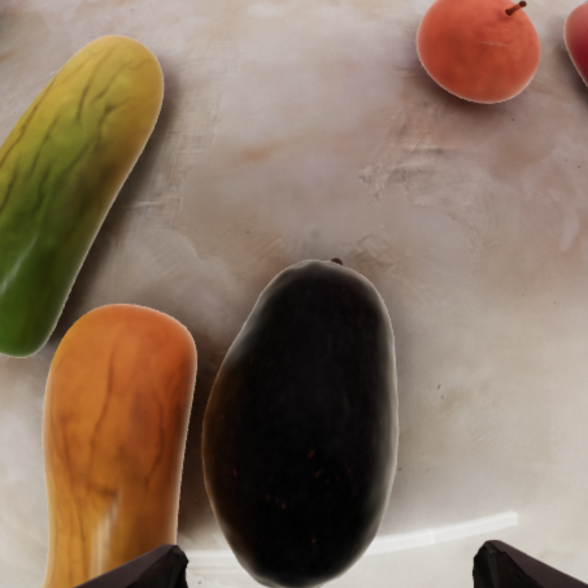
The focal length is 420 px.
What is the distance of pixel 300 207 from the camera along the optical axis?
143mm

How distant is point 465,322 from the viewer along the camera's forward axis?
132 millimetres

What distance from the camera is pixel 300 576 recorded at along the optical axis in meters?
0.082

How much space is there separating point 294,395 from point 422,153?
0.108 metres

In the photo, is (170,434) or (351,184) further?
(351,184)

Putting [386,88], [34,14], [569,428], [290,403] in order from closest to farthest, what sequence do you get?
[290,403]
[569,428]
[386,88]
[34,14]

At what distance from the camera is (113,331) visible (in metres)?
0.097

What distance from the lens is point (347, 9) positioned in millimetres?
166

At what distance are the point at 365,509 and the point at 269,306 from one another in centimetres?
5.3

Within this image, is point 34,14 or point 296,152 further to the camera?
point 34,14

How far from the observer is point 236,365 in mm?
96

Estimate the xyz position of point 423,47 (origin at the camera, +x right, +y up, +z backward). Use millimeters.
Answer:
(48, 96, -137)

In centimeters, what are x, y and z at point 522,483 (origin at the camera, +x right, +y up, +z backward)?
(7.8, -6.5, -11.8)

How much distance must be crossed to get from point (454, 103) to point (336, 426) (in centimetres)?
14.0

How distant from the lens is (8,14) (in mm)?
187

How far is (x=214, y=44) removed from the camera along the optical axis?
163 mm

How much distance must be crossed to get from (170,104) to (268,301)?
106 mm

